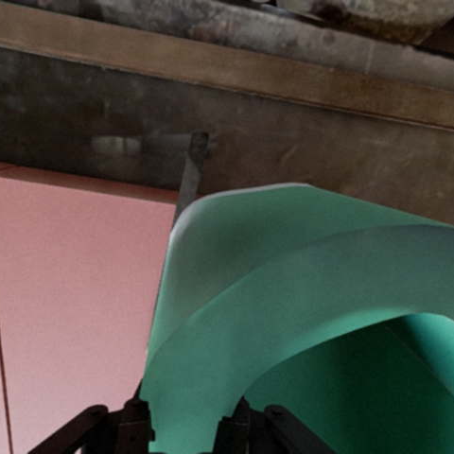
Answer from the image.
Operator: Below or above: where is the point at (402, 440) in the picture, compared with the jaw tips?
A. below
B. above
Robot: A
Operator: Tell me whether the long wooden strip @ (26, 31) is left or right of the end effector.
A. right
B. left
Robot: B
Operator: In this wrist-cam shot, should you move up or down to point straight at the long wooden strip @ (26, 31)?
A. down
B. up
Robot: B
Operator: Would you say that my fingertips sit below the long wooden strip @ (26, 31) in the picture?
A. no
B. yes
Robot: B
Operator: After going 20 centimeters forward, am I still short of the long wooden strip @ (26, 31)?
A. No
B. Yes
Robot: A
